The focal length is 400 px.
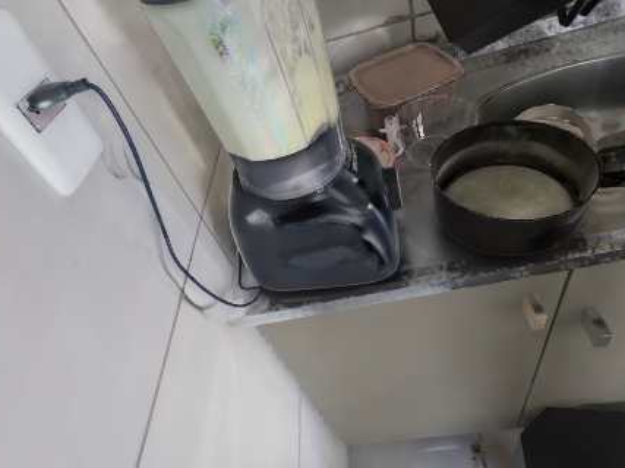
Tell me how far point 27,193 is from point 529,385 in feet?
2.88

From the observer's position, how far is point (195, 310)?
46.5cm

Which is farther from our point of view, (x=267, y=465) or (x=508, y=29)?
(x=267, y=465)

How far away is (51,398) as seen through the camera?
26.2cm

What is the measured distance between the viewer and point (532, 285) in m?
0.54

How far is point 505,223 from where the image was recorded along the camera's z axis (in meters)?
0.44

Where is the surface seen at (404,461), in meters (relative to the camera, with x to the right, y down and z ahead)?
(0.253, 0.625, 1.104)

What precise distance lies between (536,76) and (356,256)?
53.7 cm

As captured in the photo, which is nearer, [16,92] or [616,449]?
[16,92]

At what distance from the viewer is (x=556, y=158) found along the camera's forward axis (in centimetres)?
54.3

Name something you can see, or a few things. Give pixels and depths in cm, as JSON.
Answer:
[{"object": "black blender", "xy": [337, 231], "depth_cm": 44.4}, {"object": "white wall socket", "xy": [70, 141], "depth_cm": 30.8}, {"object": "container", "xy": [372, 110], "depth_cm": 68.9}, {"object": "blender jug", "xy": [256, 63], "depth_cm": 31.1}, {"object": "beige lid", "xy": [417, 62], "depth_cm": 70.8}, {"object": "dark pot", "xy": [504, 167], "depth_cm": 58.9}]

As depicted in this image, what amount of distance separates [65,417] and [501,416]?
94.0 cm

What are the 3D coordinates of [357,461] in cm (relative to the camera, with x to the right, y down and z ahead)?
(12.7, 64.2, 113.3)

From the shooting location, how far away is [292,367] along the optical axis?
2.338 feet

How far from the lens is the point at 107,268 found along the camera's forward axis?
1.101 feet

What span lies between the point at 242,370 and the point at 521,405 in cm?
67.0

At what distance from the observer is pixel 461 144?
572mm

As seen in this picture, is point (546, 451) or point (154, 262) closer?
point (154, 262)
